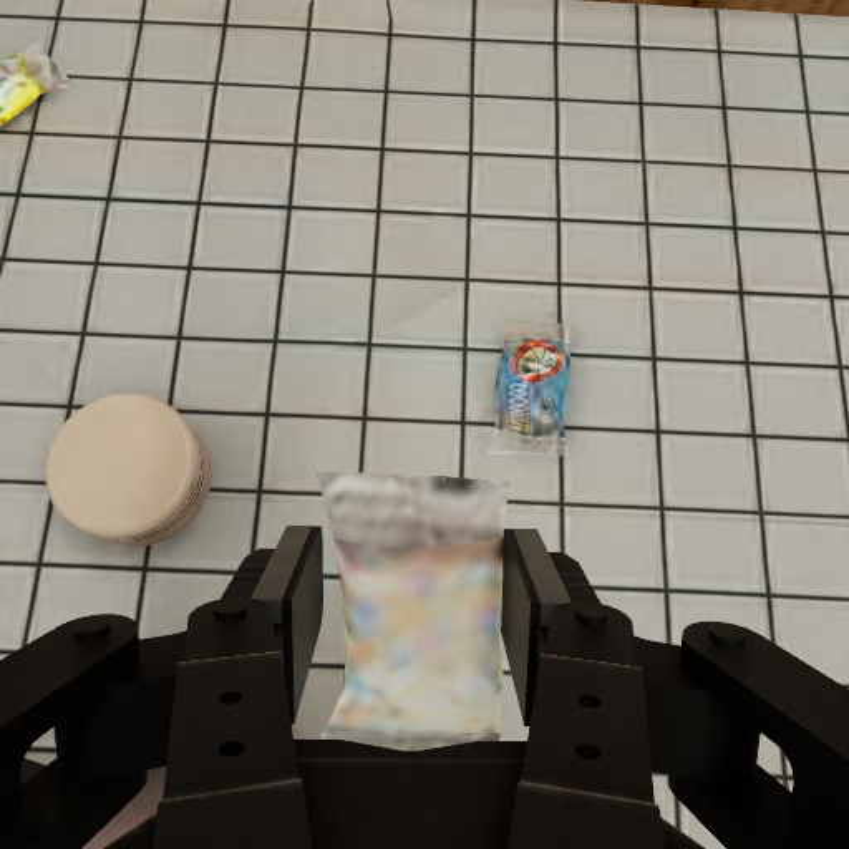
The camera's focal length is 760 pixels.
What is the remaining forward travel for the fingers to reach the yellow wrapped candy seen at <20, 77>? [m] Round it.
0.31 meters
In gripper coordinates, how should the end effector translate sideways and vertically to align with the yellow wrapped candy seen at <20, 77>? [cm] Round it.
21 centimeters left; 16 centimeters up
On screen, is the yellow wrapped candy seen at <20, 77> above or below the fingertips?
above
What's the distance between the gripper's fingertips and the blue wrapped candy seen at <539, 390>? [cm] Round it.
23 centimeters
